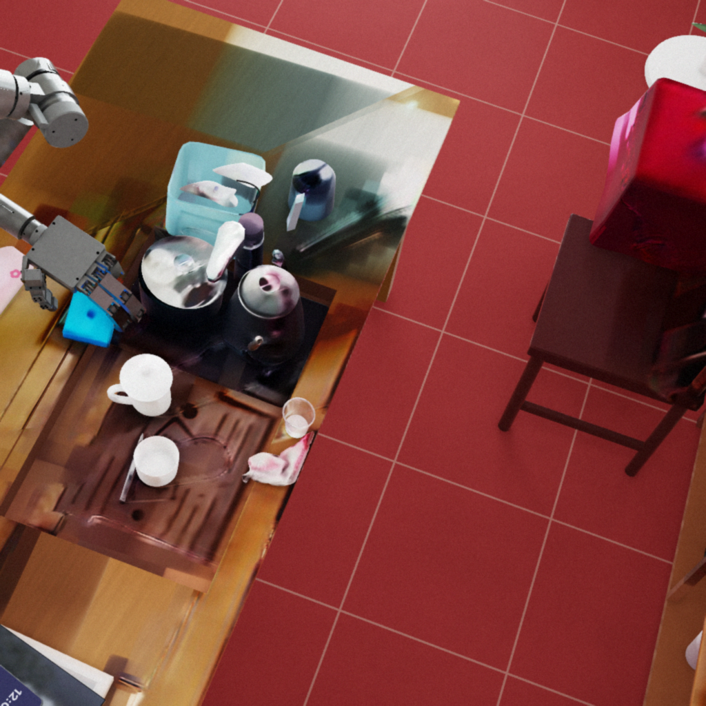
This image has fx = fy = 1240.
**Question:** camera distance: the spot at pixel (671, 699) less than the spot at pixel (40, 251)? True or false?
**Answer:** False.

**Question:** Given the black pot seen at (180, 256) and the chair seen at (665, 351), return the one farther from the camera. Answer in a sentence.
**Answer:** Ranking the black pot seen at (180, 256) and the chair seen at (665, 351) by depth, the farther comes out as the chair.

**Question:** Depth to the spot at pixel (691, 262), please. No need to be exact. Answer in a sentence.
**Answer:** The camera is separated from the spot at pixel (691, 262) by 2.8 meters.

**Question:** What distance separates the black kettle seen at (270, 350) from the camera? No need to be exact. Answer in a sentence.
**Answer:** The z-distance from the camera to the black kettle seen at (270, 350) is 2.3 meters.

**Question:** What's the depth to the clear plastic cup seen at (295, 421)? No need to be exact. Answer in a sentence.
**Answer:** The clear plastic cup seen at (295, 421) lies at roughly 2.2 meters from the camera.

